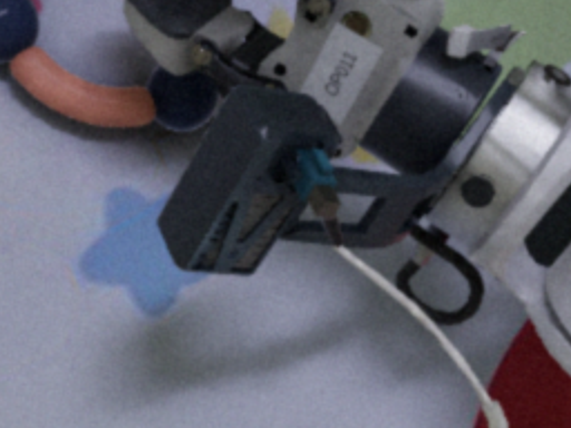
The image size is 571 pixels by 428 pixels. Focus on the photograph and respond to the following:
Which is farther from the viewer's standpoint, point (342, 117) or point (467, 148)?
point (342, 117)

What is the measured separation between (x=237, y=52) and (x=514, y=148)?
0.12m

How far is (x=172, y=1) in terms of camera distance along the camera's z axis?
45.5 centimetres

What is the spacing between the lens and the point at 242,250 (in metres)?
0.37

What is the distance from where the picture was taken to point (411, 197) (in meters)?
0.39

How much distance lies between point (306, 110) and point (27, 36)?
0.19m

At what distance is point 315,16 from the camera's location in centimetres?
42.3

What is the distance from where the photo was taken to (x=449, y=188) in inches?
16.29

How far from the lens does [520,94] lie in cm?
40.8

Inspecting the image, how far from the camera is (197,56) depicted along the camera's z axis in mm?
440

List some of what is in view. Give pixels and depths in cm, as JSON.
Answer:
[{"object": "pink curved stick", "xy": [101, 105], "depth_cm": 50.1}]

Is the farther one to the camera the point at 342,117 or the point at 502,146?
the point at 342,117

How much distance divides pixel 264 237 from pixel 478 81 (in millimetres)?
107

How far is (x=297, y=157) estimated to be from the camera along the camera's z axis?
345 mm

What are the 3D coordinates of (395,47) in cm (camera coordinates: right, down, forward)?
(4.1, -6.2, 41.7)

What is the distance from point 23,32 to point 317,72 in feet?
0.48

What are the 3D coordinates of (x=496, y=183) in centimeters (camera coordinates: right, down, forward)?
(7.7, -1.1, 40.6)
